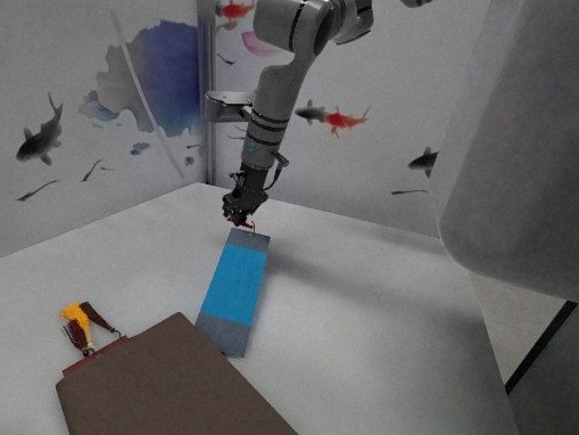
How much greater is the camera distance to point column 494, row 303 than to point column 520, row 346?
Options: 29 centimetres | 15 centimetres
29 centimetres
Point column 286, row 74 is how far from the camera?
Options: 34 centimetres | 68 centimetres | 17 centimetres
34 centimetres
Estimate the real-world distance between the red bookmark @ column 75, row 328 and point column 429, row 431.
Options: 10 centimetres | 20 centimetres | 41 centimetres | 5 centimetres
41 centimetres
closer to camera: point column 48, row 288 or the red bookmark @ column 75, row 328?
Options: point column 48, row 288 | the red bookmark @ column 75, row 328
the red bookmark @ column 75, row 328
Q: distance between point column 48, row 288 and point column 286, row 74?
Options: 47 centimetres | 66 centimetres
47 centimetres
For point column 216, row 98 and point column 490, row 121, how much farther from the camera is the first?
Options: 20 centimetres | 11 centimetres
20 centimetres
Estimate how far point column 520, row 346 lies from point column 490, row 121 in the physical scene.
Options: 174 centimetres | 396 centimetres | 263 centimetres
174 centimetres
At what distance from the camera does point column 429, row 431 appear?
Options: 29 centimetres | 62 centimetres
29 centimetres
